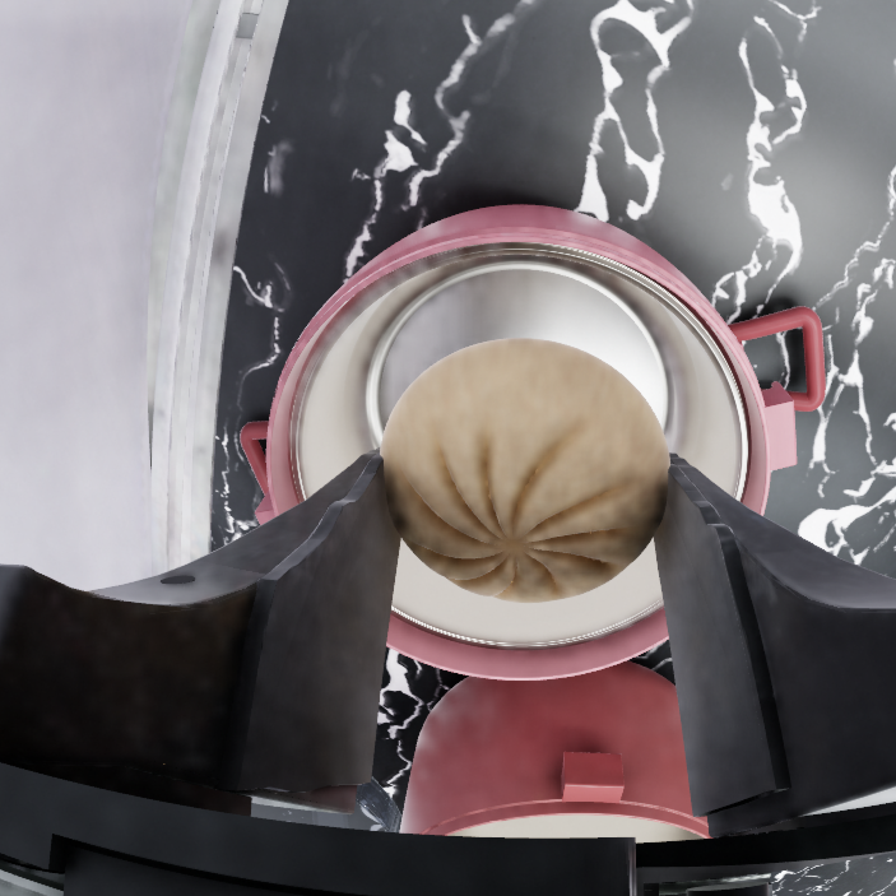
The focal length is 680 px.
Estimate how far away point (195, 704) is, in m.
0.060
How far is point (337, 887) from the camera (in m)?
0.025
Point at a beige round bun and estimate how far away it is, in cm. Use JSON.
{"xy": [521, 464], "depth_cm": 11.5}
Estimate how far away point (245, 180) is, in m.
0.213
